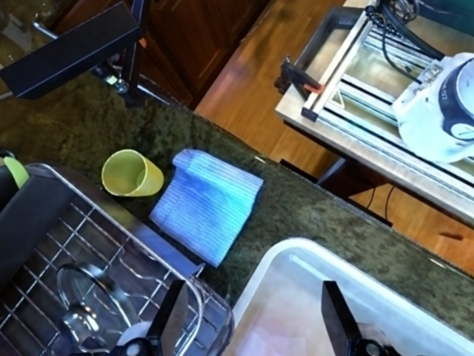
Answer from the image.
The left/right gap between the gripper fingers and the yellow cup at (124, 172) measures 23.6 cm to the left.
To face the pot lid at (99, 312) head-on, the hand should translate 19.7 cm to the left and 14.6 cm down.
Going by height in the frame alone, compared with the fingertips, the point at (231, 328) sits lower.
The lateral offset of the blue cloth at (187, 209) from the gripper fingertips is 12.3 cm to the left.
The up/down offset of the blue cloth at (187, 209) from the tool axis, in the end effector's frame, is 7.5 cm down.
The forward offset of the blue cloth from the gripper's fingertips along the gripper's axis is 28.9 cm.
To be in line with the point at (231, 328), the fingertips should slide 3.8 cm to the left.
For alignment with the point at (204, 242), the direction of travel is left.
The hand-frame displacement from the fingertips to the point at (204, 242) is 8.9 cm to the left, 12.7 cm down and 26.4 cm forward.
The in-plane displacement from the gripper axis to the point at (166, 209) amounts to 16.5 cm to the left and 7.8 cm down.
